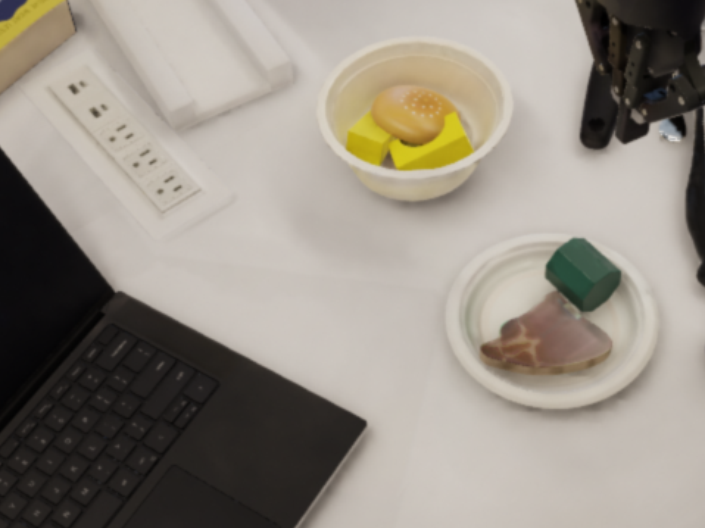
How far back from the lens is the white tray at (x=190, y=47) (mm)? -> The white tray at (x=190, y=47) sits 1119 mm from the camera.
What is the distance between the camera and the white power strip at (x=131, y=153) (mm)? -> In this image, the depth of the white power strip at (x=131, y=153) is roughly 1055 mm.
How far from the camera would you say the spot at pixel (x=399, y=11) is (mm)? -> In this image, the depth of the spot at pixel (x=399, y=11) is roughly 1145 mm.
the depth at the green toy block at (x=580, y=259) (mm)? -> In camera coordinates, the green toy block at (x=580, y=259) has a depth of 912 mm.
